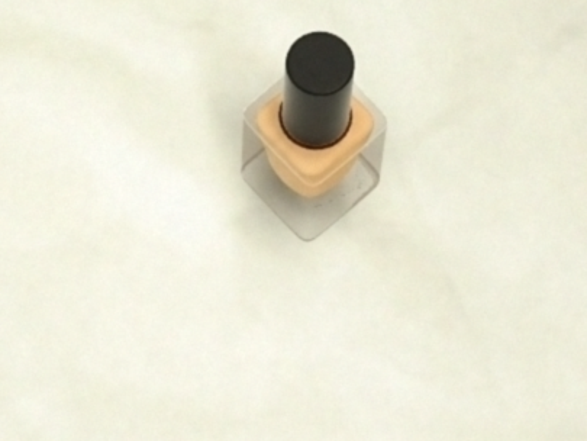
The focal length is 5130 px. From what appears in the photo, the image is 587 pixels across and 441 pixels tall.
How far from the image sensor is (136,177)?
131.4 centimetres

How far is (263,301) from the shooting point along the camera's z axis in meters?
1.307

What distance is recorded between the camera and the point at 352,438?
1293mm

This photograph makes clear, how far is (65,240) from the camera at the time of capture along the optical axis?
1.308 metres

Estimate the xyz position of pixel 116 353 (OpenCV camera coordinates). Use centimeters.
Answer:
(-4.5, 3.4, 130.0)

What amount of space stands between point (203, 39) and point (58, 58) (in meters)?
0.038

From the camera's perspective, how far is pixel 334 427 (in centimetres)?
129.4

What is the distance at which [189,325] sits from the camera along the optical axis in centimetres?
130.5

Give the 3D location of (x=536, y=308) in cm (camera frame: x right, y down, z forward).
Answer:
(6.2, 2.2, 130.9)

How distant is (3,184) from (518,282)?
134mm

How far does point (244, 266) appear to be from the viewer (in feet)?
4.297

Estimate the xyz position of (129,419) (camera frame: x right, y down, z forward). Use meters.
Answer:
(-0.041, 0.050, 1.292)

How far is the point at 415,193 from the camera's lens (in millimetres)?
1316

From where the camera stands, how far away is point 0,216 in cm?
131.0
